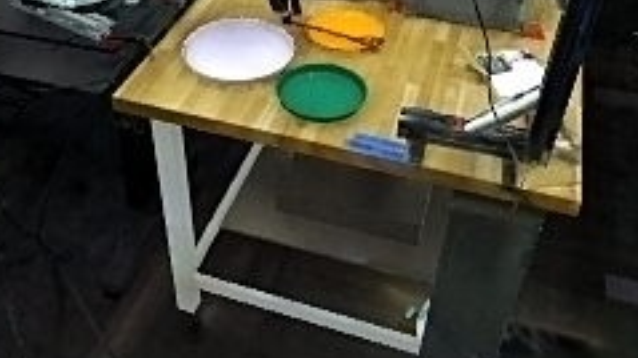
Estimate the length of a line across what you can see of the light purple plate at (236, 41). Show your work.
Real span ≈ 24.8 cm
Edges: (181, 52), (292, 52)
Apparent span = 292 - 181 = 111 px
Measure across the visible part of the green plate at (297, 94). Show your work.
Real span ≈ 18.8 cm
Edges: (275, 93), (367, 93)
Apparent span = 367 - 275 = 92 px
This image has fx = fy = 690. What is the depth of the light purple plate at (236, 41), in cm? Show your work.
Depth = focal length * real span / apparent span = 690 * 24.8 / 111 = 154.2 cm
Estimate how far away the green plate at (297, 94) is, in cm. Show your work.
Depth = focal length * real span / apparent span = 690 * 18.8 / 92 = 141.0 cm
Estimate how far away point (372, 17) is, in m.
1.62
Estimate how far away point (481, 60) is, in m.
1.47
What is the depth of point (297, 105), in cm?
136.9
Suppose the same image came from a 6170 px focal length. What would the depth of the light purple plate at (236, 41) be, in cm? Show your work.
Depth = focal length * real span / apparent span = 6170 * 24.8 / 111 = 1378.5 cm
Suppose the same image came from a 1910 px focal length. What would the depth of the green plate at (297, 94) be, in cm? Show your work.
Depth = focal length * real span / apparent span = 1910 * 18.8 / 92 = 390.3 cm
